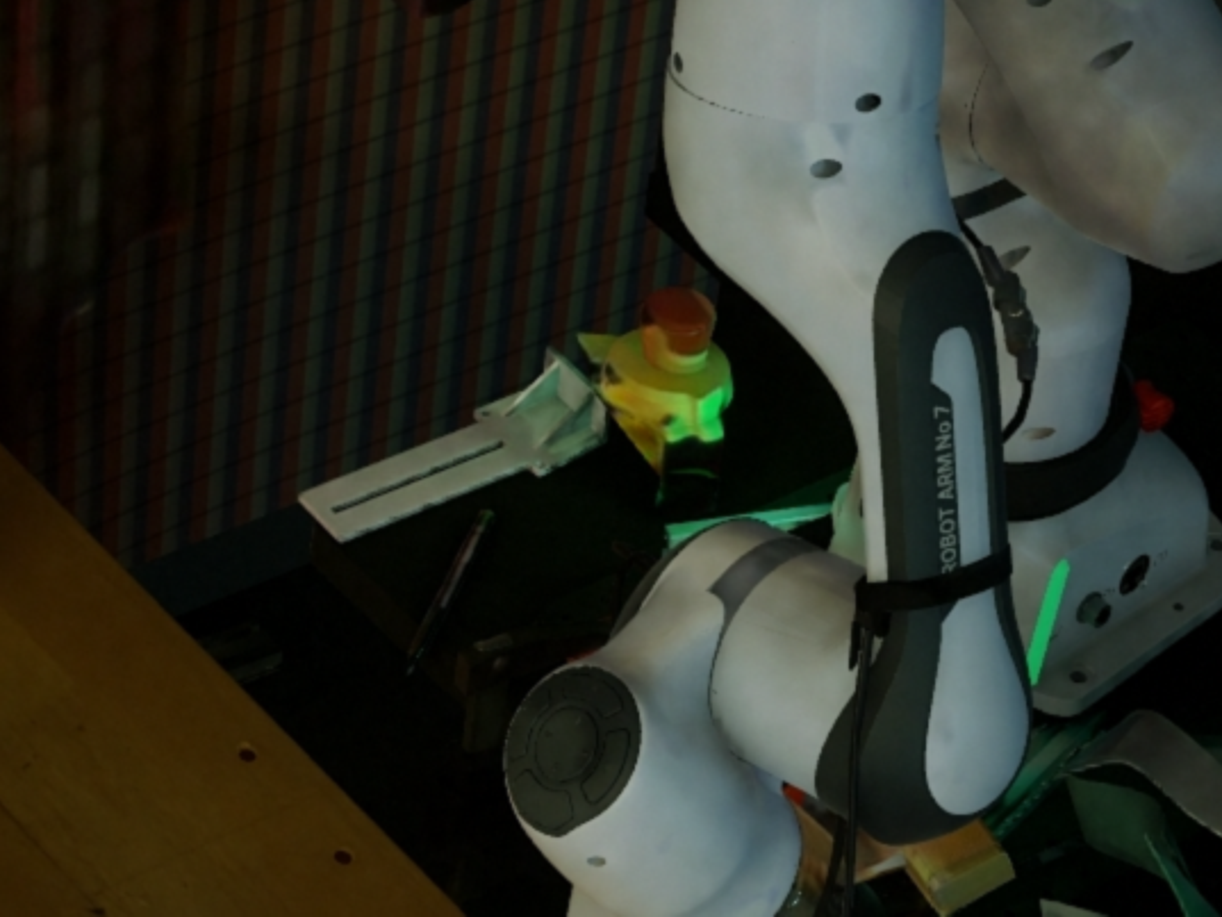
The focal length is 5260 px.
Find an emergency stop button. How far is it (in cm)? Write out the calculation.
Pixel: (674, 381)
Edges: (641, 309), (705, 512)
Size in the image = √((705 − 641)² + (512 − 309)²) = 213 px
Physical size ≈ 11.3 cm
Distance = focal length × physical size / size in the image = 5260 × 11.3 / 213 = 279.1 cm
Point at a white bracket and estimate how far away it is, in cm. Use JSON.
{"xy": [542, 438], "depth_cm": 277.7}
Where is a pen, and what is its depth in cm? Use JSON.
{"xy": [460, 574], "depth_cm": 268.8}
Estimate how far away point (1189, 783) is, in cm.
248.5
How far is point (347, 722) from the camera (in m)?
3.803
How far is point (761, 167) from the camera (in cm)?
209.1
